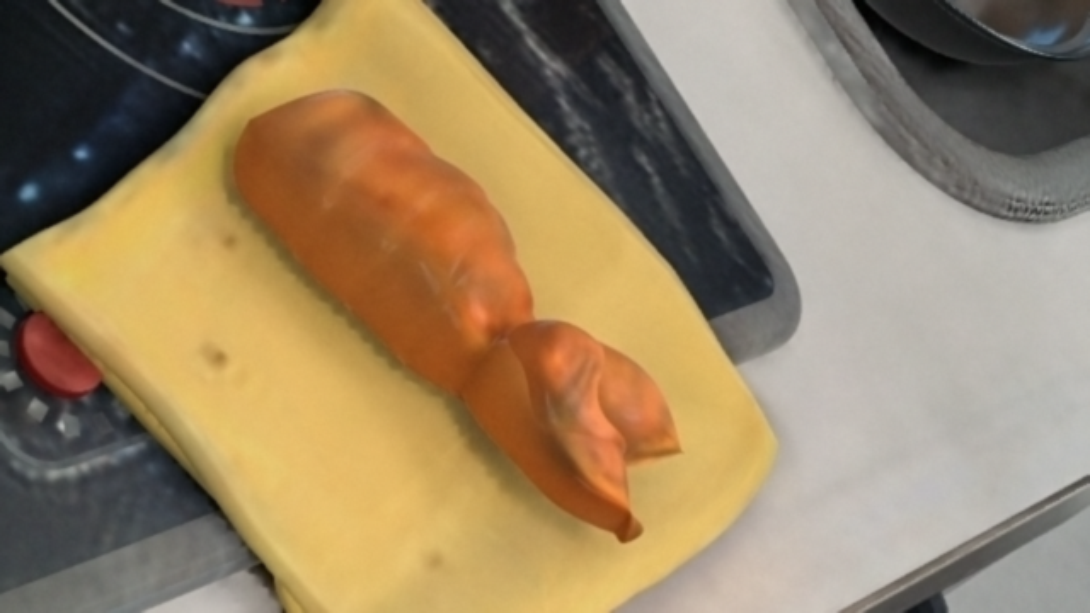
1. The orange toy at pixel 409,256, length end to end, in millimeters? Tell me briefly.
close to 72 mm
